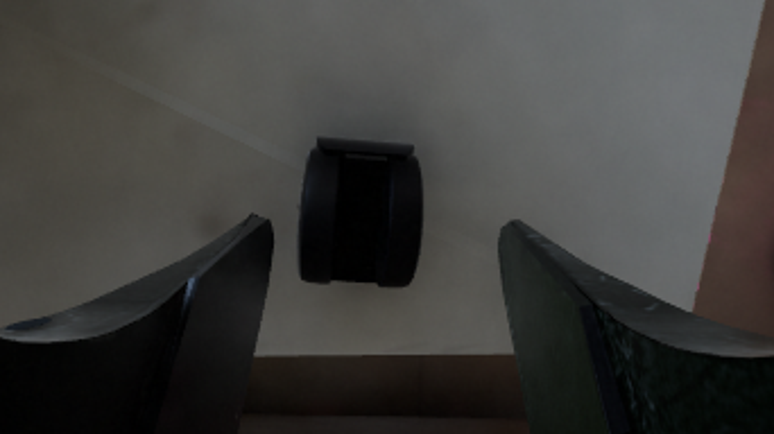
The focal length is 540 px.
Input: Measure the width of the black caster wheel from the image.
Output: Roughly 34 mm.
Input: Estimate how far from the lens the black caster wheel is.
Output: Roughly 157 mm.
